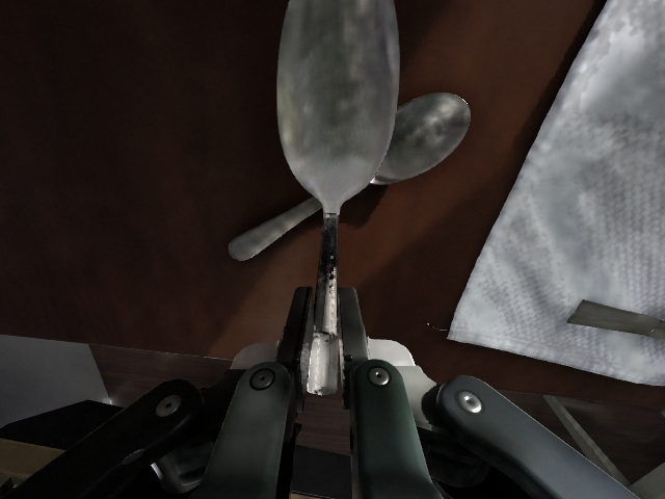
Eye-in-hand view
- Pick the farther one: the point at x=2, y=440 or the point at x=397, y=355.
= point at x=2, y=440
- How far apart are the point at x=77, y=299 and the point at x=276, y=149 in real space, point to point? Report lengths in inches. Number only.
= 6.6
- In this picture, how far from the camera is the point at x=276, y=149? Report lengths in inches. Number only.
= 4.8
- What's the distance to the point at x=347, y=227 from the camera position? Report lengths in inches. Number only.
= 5.4
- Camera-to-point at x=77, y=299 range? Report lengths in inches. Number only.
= 6.4
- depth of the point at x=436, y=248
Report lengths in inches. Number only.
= 5.7
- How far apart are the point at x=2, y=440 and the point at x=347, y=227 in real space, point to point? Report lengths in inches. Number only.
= 16.3
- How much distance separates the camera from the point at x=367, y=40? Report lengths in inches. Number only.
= 2.4
